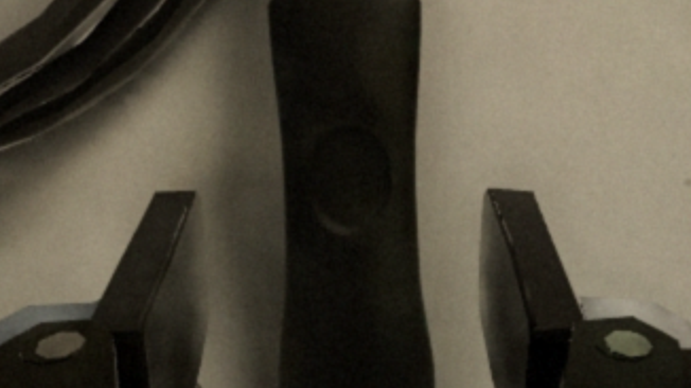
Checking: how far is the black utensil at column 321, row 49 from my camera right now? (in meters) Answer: The camera is 0.141 meters from the black utensil at column 321, row 49.
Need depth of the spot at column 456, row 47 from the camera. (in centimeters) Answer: It's about 17.5 centimeters away.
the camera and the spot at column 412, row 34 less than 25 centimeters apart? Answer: yes
